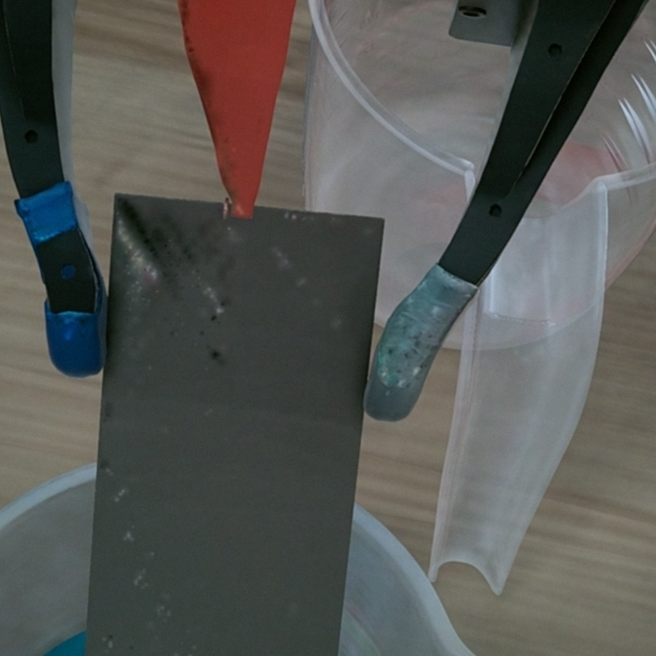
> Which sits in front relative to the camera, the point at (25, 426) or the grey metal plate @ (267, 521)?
grey metal plate @ (267, 521)
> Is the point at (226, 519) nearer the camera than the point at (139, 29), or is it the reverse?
point at (226, 519)
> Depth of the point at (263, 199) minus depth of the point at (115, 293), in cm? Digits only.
17.2
